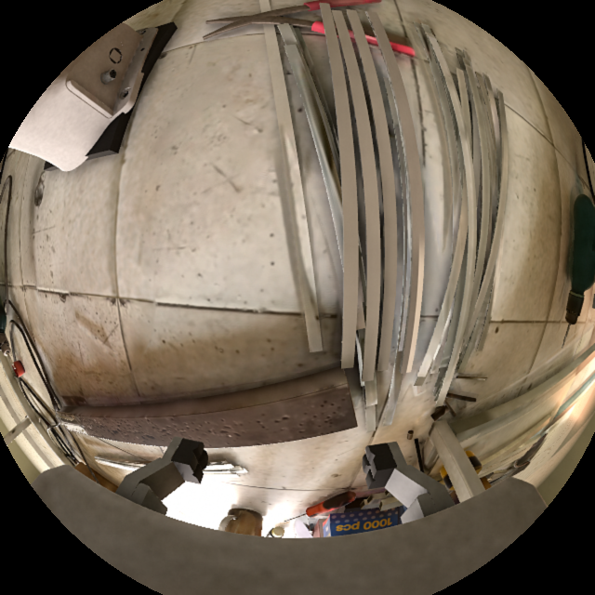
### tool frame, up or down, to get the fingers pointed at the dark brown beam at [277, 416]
down

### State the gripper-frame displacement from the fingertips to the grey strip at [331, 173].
right 3 cm, up 15 cm, forward 10 cm

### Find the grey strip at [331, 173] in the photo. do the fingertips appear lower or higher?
lower

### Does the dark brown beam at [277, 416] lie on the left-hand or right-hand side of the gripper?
left

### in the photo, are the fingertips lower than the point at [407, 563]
no

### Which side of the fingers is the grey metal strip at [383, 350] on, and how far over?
right 9 cm

